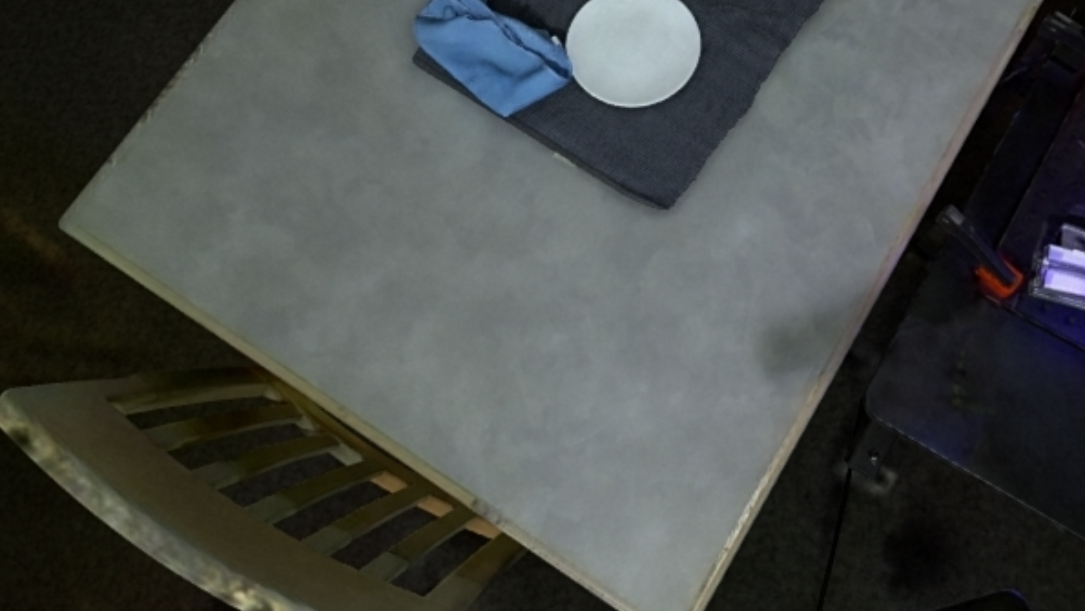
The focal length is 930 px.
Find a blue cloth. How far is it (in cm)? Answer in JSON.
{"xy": [500, 55], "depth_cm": 95.7}
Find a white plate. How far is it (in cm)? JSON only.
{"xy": [662, 53], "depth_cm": 96.5}
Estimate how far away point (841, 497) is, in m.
1.55
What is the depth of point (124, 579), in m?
1.58
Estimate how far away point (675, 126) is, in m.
0.95
